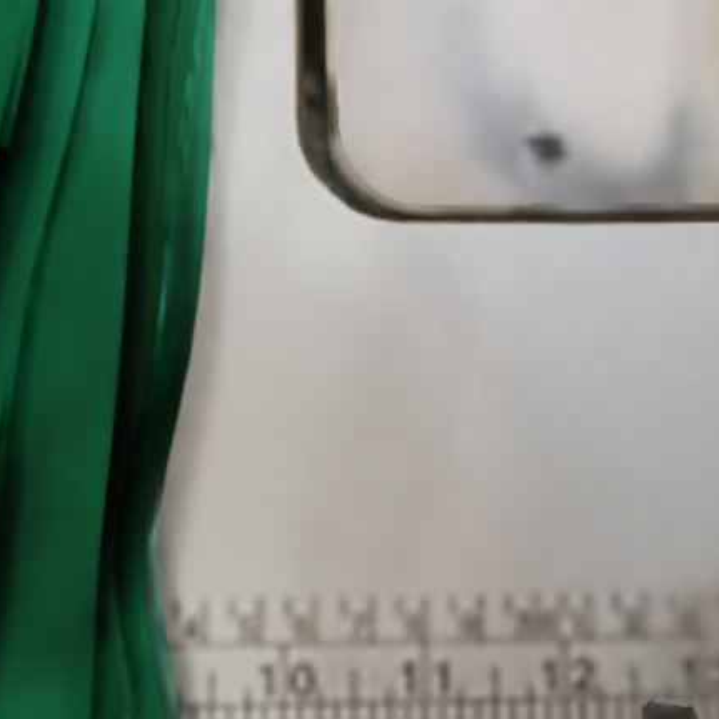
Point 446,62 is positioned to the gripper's right.
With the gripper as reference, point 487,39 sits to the right.
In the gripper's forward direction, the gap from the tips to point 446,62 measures 115 mm.
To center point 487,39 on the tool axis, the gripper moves 23 mm right and 56 mm up.
